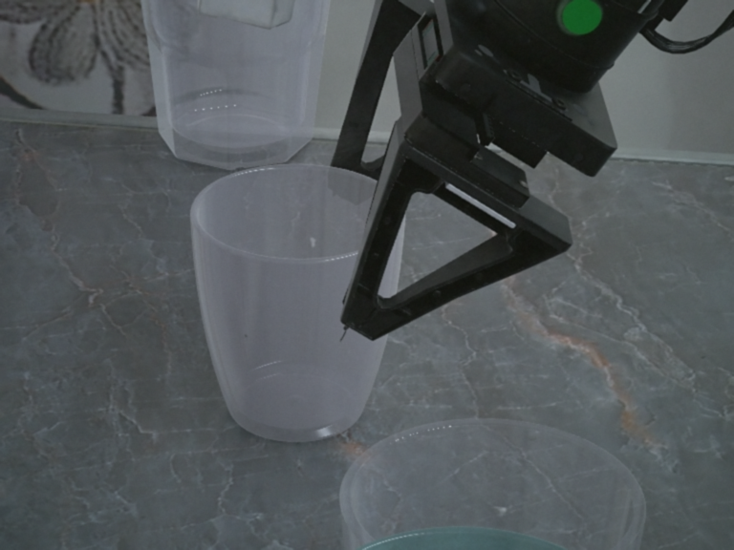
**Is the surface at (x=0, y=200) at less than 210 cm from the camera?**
yes

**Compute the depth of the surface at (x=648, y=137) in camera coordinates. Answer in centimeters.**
124

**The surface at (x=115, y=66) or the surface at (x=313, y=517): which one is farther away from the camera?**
surface at (x=115, y=66)

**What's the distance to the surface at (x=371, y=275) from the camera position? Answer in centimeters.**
87

